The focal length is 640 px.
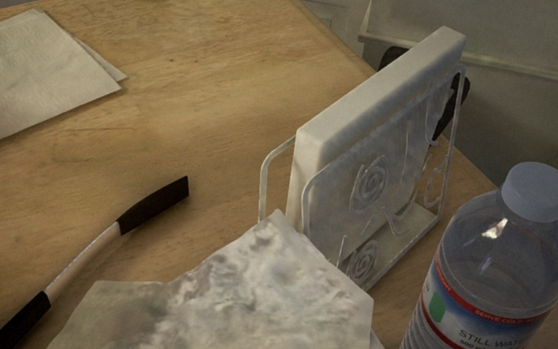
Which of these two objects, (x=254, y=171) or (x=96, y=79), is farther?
(x=96, y=79)

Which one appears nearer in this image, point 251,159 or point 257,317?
point 257,317

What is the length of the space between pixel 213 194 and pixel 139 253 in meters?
0.083

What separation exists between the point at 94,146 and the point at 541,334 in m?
0.396

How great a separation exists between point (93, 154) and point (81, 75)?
0.113 metres

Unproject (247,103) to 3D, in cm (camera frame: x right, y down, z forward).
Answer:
(-3.1, -6.9, 62.2)

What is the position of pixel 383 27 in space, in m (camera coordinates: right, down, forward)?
(0.136, -0.192, 0.835)

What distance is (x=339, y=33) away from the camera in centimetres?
150.2

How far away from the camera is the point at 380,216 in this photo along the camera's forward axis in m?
0.495

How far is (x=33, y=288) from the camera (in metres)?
0.463

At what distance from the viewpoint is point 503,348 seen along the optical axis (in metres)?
0.326

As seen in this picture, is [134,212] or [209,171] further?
[209,171]

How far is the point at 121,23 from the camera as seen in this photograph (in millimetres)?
707

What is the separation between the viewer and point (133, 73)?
2.120ft

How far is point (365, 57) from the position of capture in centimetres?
87.3

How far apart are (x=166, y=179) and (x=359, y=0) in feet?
3.268

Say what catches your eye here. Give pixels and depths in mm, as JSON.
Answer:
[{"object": "crumpled sheet", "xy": [195, 333], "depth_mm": 300}, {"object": "white carved holder", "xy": [354, 177], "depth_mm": 404}, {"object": "water bottle", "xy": [498, 239], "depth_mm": 292}, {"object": "white paper towel", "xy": [31, 64], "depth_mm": 643}]

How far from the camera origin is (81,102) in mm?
603
